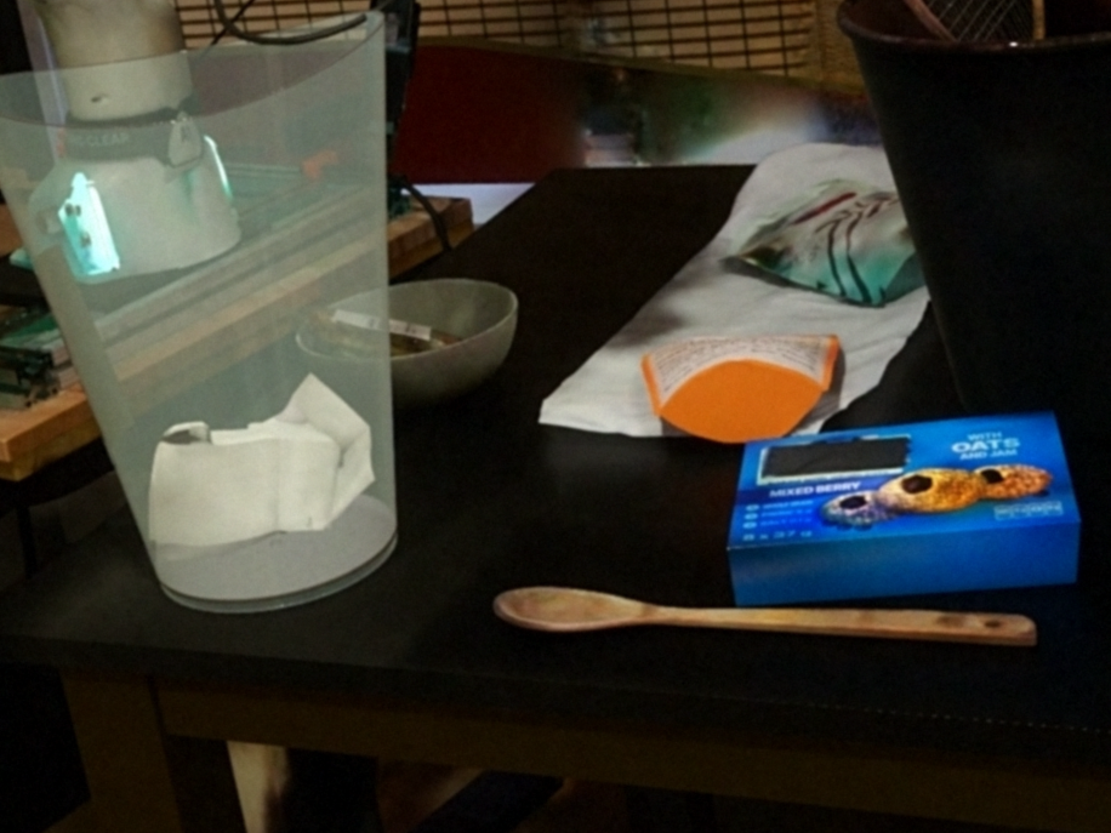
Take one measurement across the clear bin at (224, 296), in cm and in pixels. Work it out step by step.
Real size ≈ 36.1 cm
Edge pixels: (171, 52), (271, 609)
Apparent size = √((271 − 171)² + (609 − 52)²) = 566 px
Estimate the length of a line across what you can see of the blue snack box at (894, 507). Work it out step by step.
Real size ≈ 19.2 cm
Edge pixels: (732, 519), (1074, 495)
Apparent size = √((1074 − 732)² + (519 − 495)²) = 343 px
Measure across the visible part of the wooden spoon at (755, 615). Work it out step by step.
Real size ≈ 30.7 cm
Edge pixels: (493, 607), (1034, 624)
Apparent size = √((1034 − 493)² + (624 − 607)²) = 541 px
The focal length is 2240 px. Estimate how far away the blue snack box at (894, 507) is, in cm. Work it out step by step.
Distance from the camera = focal length × real size / apparent size = 2240 × 19.2 / 343 = 125.4 cm
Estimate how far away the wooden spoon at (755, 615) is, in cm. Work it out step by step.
Distance from the camera = focal length × real size / apparent size = 2240 × 30.7 / 541 = 127.1 cm
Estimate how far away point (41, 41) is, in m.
3.091
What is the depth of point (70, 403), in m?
1.811
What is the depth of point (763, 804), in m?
2.469
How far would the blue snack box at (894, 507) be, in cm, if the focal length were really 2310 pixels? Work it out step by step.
Distance from the camera = focal length × real size / apparent size = 2310 × 19.2 / 343 = 129.3 cm
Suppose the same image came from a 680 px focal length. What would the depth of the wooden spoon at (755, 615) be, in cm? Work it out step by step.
Distance from the camera = focal length × real size / apparent size = 680 × 30.7 / 541 = 38.6 cm
